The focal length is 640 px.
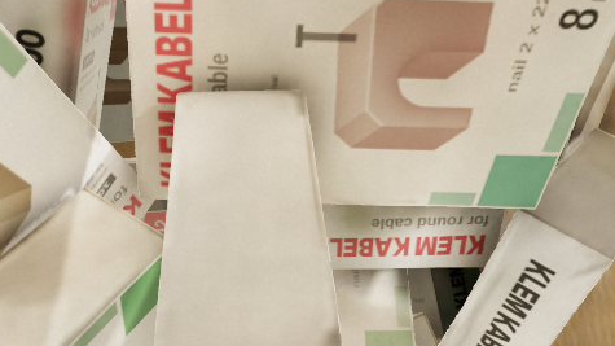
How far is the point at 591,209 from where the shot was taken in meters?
0.170

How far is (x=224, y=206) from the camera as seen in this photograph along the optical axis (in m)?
0.099

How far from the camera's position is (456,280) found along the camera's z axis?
0.258 m

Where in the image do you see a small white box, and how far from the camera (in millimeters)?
(263, 253), 92 millimeters

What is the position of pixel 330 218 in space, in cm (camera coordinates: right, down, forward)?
(0.6, 1.3, 17.9)

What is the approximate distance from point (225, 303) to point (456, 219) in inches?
4.29

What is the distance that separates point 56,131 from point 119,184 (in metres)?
0.029

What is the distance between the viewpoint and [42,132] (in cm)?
10.5

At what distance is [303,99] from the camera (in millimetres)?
123

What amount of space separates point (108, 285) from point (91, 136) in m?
0.031

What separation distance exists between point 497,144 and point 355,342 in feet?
0.238

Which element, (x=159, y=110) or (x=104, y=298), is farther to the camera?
(x=159, y=110)

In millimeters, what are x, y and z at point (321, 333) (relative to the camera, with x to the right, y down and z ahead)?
(2, 21, 83)

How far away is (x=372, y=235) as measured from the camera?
0.598 feet

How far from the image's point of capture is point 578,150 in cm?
19.5

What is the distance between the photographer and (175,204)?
0.098 metres
